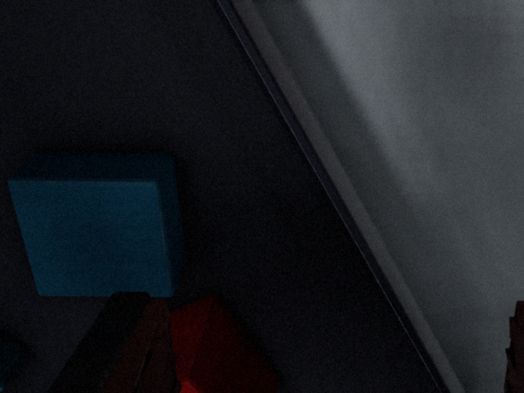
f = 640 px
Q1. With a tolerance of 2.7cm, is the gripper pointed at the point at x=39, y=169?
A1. No

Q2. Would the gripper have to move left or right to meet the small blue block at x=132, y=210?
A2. Left

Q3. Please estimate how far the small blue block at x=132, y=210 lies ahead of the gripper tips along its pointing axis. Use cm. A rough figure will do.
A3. Around 4cm

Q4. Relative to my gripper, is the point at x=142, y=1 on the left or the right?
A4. Left

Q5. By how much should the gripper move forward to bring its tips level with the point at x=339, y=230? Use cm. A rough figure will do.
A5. Around 5cm

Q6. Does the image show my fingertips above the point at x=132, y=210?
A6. No

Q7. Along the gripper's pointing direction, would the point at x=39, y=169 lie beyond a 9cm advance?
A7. No

